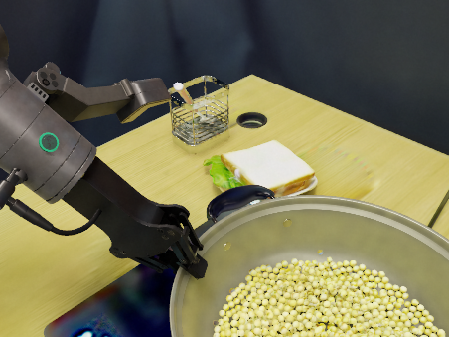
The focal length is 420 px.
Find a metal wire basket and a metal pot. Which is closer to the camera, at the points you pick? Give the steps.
Metal wire basket: at (213, 134), depth ≈ 81.9 cm
Metal pot: at (437, 271), depth ≈ 40.6 cm
Comparison: 40.6 < 81.9
Answer: metal pot
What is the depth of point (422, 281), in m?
0.422
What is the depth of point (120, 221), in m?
0.346
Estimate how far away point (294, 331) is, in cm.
42.0
